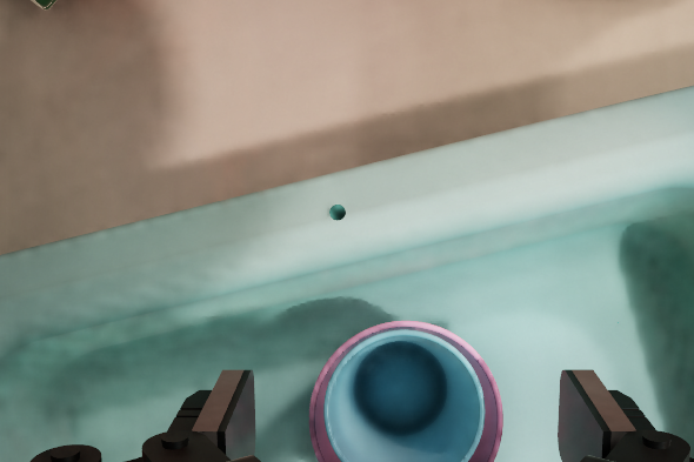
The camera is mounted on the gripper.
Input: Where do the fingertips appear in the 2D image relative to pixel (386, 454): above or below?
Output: The fingertips appear above pixel (386, 454) in the 2D image.
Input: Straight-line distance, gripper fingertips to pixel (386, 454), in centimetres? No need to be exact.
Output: The fingertips are 3 centimetres from pixel (386, 454).
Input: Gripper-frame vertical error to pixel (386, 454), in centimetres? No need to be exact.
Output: Move 2 centimetres down.
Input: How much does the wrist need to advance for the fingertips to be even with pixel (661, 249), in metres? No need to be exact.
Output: Something like 0.06 metres.
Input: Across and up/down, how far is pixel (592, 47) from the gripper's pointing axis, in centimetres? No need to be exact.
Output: Shift 7 centimetres right and 9 centimetres up.
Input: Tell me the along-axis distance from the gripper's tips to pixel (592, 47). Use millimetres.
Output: Close to 133 millimetres.
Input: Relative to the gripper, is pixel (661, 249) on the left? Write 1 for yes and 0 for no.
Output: 0
